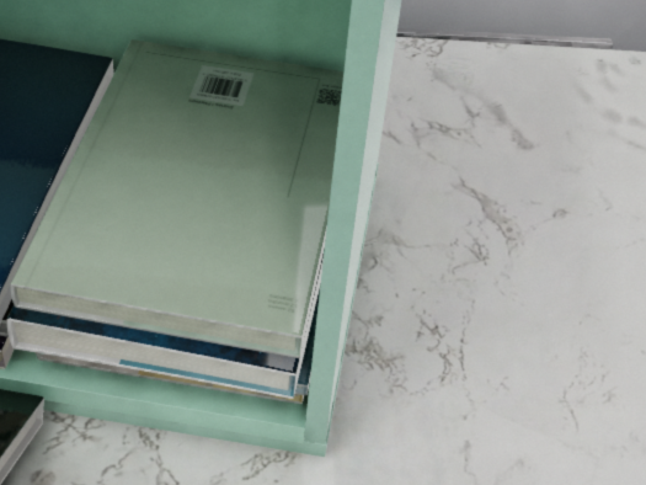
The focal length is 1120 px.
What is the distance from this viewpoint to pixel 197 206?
624mm

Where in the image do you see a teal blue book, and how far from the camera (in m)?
[20, 326], 0.586 m

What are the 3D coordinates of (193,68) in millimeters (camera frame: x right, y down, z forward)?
(-81, -110, 709)

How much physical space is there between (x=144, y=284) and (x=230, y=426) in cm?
9.7

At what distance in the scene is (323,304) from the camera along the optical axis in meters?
0.539

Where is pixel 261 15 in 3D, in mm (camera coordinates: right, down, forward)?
(-38, -142, 703)

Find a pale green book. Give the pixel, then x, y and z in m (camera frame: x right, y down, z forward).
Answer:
(186, 161), at (-0.078, -0.046, 0.648)

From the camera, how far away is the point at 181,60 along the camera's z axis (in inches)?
28.09

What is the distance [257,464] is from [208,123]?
0.203 m

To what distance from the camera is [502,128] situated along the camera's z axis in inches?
33.18

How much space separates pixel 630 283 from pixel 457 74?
0.237 meters

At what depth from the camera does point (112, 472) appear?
61.6cm

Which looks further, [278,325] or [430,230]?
[430,230]

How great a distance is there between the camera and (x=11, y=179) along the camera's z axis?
2.134 feet

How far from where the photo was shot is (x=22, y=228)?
0.625 meters

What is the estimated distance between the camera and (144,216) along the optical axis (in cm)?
61.6

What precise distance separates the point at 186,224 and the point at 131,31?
0.178 m
